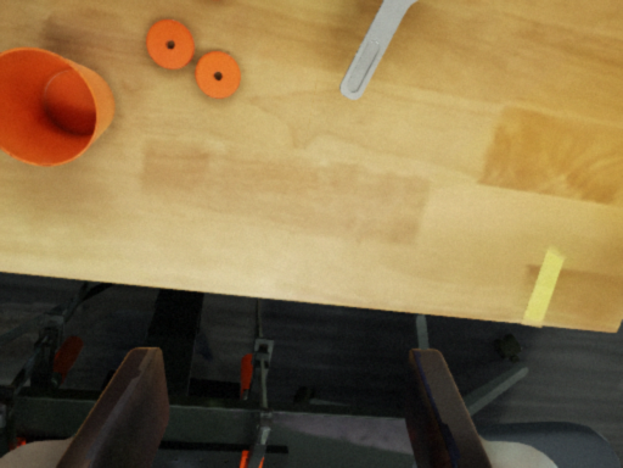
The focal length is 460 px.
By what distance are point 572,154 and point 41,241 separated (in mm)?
516

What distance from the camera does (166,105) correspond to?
1.301ft

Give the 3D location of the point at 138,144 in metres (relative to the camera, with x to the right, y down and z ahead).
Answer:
(-0.151, -0.078, 0.404)

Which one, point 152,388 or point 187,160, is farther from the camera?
point 187,160

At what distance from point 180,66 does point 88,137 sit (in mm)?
97

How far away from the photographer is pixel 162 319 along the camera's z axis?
2.253 ft

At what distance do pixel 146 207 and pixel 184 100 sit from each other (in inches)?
4.04

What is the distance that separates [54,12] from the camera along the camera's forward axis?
36.3cm

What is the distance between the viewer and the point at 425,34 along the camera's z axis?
1.337ft

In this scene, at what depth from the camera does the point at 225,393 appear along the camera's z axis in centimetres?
127.6

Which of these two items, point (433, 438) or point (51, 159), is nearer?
point (433, 438)

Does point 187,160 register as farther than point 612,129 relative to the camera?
No

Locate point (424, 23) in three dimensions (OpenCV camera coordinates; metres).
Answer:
(0.098, -0.184, 0.404)

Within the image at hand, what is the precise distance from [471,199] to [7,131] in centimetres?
40.2

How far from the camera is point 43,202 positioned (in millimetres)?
408

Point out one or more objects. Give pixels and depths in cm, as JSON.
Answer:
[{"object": "orange cup", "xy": [59, 90], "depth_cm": 37.8}, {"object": "orange disc", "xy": [181, 35], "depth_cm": 37.2}, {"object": "yellow tape", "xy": [535, 319], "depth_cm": 52.5}, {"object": "grey measuring cup", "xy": [354, 74], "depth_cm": 35.8}]

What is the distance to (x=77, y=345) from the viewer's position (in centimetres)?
57.3

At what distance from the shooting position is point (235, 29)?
38.5 centimetres
